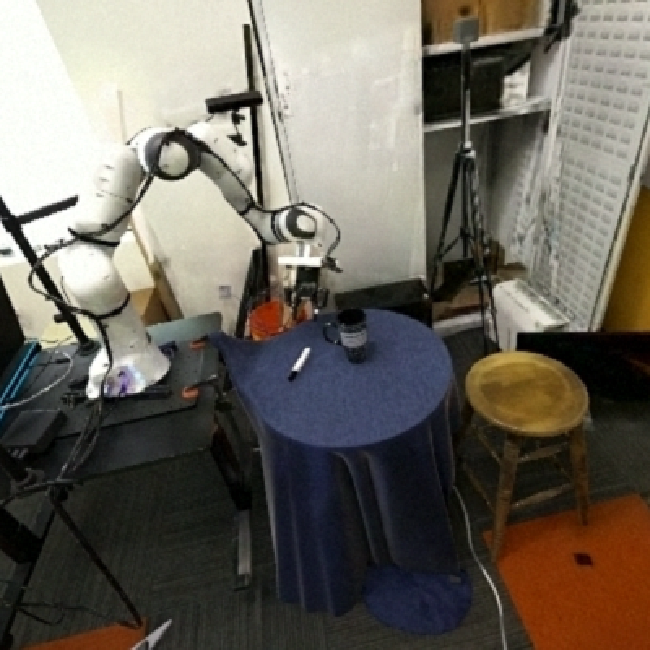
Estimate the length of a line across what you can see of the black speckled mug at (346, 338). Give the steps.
Physical size ≈ 15.1 cm
Opposite edges: (346, 308), (346, 359)
Apparent size = 359 - 308 = 51 px
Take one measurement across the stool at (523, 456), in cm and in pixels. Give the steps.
Physical size ≈ 43.8 cm
Opposite edges: (456, 458), (586, 456)
Apparent size = sqrt((586 - 456)^2 + (458 - 456)^2) = 130 px
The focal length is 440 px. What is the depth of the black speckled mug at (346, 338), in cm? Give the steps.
Distance = focal length * physical size / apparent size = 440 * 15.1 / 51 = 130.3 cm
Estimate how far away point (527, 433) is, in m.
1.210
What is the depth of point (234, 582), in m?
1.414
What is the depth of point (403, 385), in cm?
121.5
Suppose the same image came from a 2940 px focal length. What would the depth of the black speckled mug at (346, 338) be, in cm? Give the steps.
Distance = focal length * physical size / apparent size = 2940 * 15.1 / 51 = 870.5 cm
